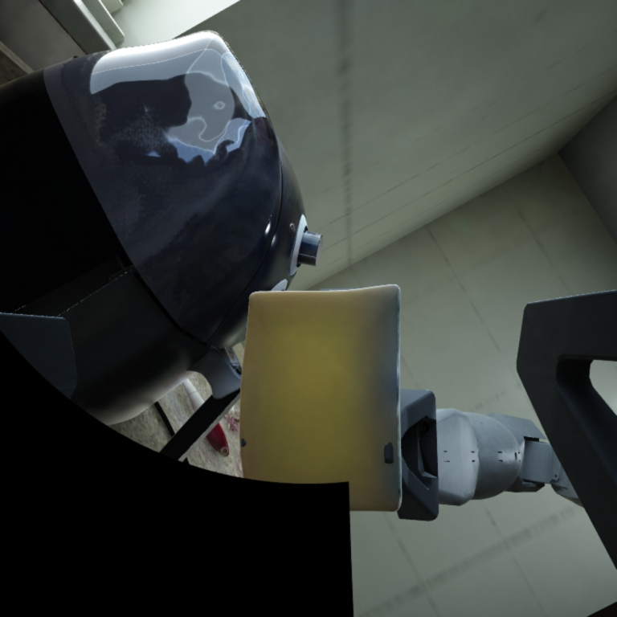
### nearer the camera? the air fryer basket handle at 221,369 or the sponge at 310,351
The sponge.

### Estimate the true distance between the air fryer basket handle at 221,369 and the sponge at 310,351.
245 mm.

### What depth would a depth sensor at the camera report for the point at 211,242?
344 mm.

### Of the point at 216,75 and the point at 533,72, which has the smaller depth?
The point at 216,75.

### Is the point at 273,553 located more distant from the camera compared to the point at 410,502? Yes or no?
No.

### Nearer to camera: the point at 565,10, or the point at 44,84?
The point at 44,84.

